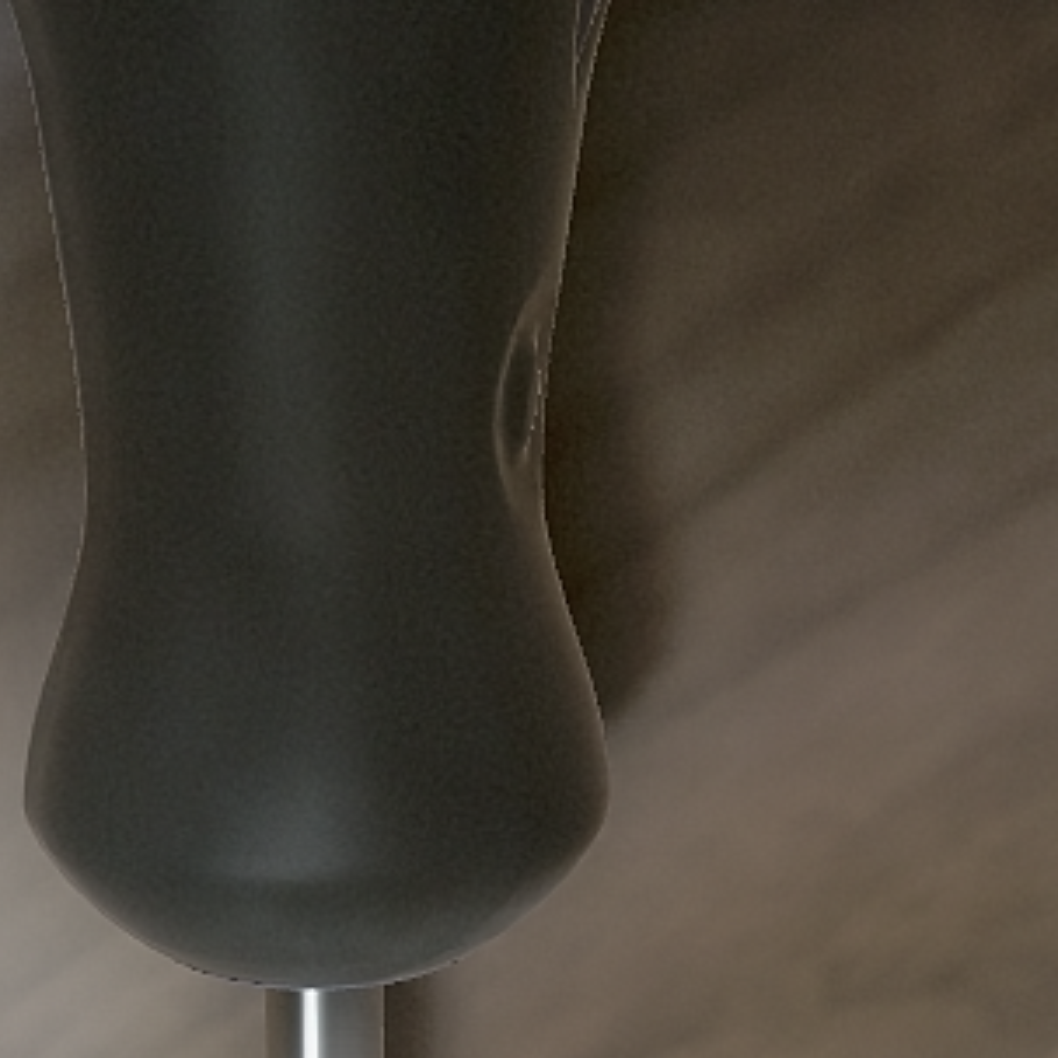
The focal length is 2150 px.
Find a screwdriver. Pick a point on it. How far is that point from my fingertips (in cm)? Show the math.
Where the fingertips would meet: pixel (548, 830), depth ~ 7.6 cm
Screwdriver: pixel (312, 679), depth ~ 9.3 cm
Ahead = object depth - fingertip depth = 9.3 - 7.6 = 1.7 cm
Right of the fingertips ~ -1.0 cm
Down from the fingertips ~ -0.5 cm
Straight-line distance = sqrt(ahead**2 + right**2 + down**2) = sqrt(1.7**2 + (-1.0)**2 + (-0.5)**2) = 2.0 cm
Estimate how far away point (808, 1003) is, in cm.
12.5
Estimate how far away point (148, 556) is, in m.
0.095
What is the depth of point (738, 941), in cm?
12.4
